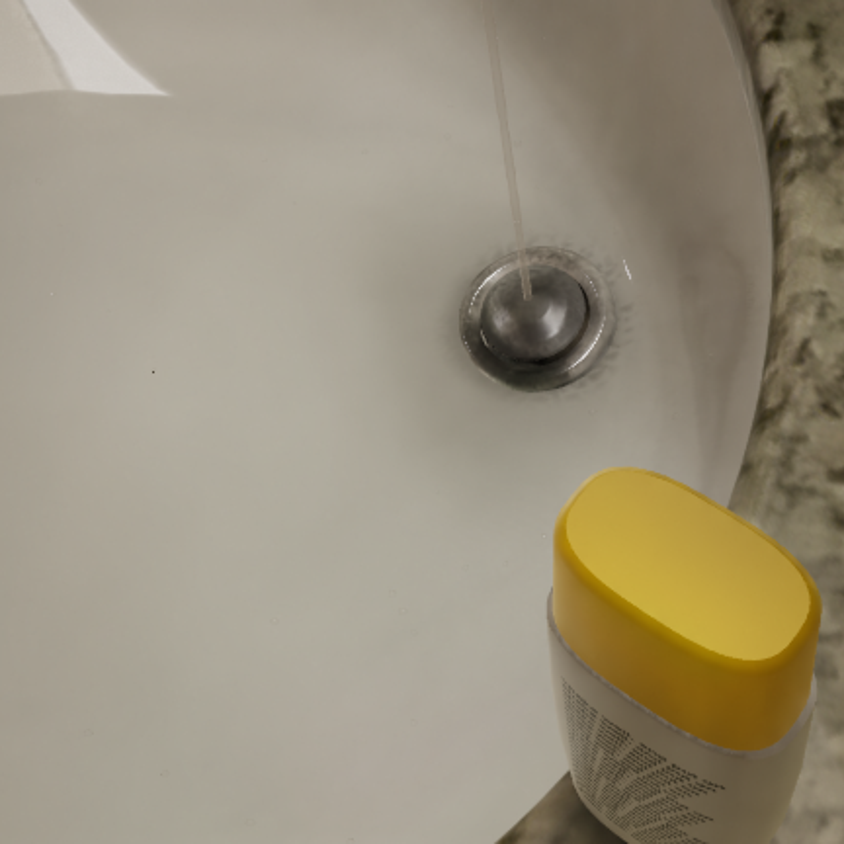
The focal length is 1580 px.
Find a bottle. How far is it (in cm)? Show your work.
Pixel: (710, 794)
Opposite edges: (555, 703), (796, 782)
Size in pixels = √((796 − 555)² + (782 − 703)²) = 254 px
Real size ≈ 3.9 cm
Depth = focal length × real size ÷ size in pixels = 1580 × 3.9 ÷ 254 = 24.3 cm
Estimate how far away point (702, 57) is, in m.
0.46
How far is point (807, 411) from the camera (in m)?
0.33
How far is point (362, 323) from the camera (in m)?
0.53
